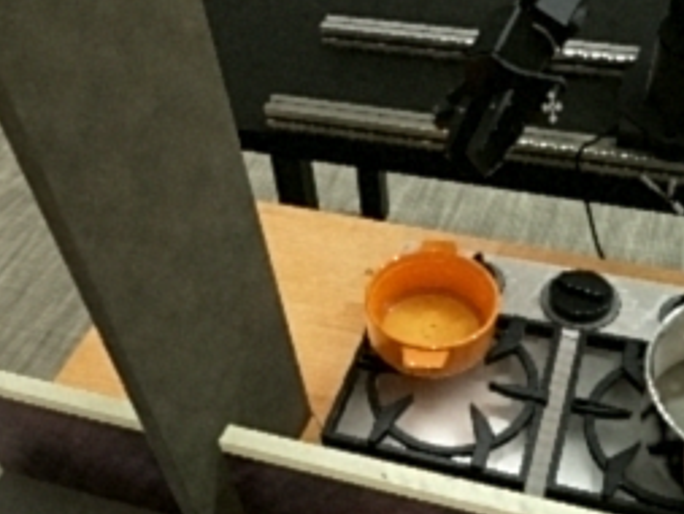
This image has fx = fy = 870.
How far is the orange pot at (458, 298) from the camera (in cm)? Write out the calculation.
True size ≈ 9.1 cm
Edges: (365, 308), (496, 308)
Size in pixels = 496 - 365 = 131 px
Depth = focal length * true size / size in pixels = 870 * 9.1 / 131 = 60.4 cm
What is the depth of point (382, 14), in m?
1.04
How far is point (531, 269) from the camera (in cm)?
68.5
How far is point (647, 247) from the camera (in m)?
1.75
